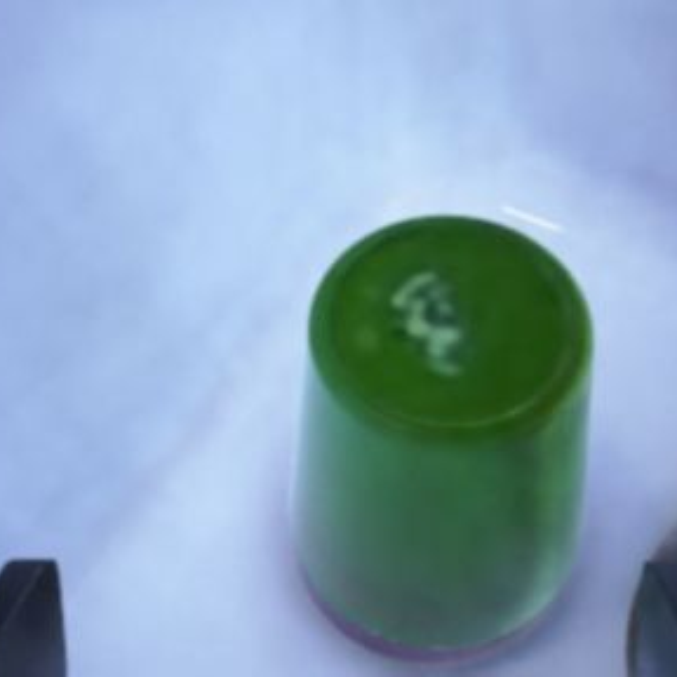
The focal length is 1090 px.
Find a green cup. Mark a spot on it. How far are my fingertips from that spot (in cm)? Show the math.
Where the fingertips would meet: at (352, 577), depth ≈ 16.9 cm
Green cup: at (384, 499), depth ≈ 21.9 cm
Ahead = object depth - fingertip depth = 21.9 - 16.9 = 5.0 cm
Right of the fingertips ≈ 0.5 cm
Down from the fingertips ≈ -0.5 cm
Total distance = √(ahead² + right² + down²) = √(5.0² + 0.5² + (-0.5)²) = 5.0 cm
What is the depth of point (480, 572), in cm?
23.7
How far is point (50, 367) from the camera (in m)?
0.27
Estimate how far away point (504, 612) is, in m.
0.26
